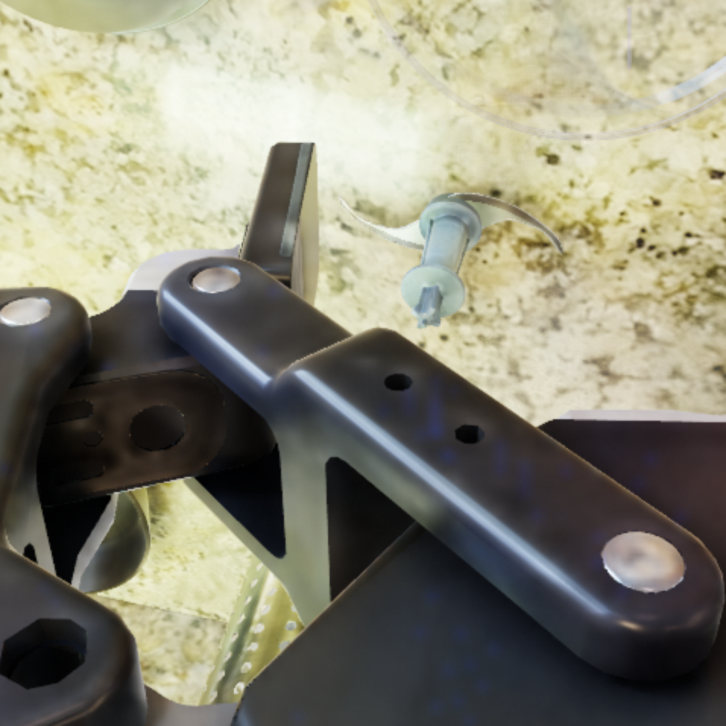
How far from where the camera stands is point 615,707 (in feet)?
0.246

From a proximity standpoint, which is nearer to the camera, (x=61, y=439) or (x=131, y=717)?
(x=131, y=717)

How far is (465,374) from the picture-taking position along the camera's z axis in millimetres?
566

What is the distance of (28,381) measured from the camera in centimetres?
10.2

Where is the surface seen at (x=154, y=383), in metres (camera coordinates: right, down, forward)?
(-0.021, 0.002, 0.114)

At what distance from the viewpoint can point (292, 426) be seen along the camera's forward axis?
10.0cm

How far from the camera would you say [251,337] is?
0.350 feet

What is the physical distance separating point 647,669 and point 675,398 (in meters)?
0.492

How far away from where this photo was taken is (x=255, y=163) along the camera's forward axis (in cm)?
50.6

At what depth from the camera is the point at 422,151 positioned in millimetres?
482

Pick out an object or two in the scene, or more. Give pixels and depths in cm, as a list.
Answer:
- blender blade shaft (447, 293): 45.8 cm

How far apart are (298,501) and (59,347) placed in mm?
27

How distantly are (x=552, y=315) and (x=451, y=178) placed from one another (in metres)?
0.088

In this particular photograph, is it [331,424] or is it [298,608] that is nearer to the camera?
[331,424]

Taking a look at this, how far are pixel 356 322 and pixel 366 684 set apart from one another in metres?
0.482

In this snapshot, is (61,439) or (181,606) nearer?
(61,439)

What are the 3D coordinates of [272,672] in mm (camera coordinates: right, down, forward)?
(-6, 22, 79)

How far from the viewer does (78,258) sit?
56.9 centimetres
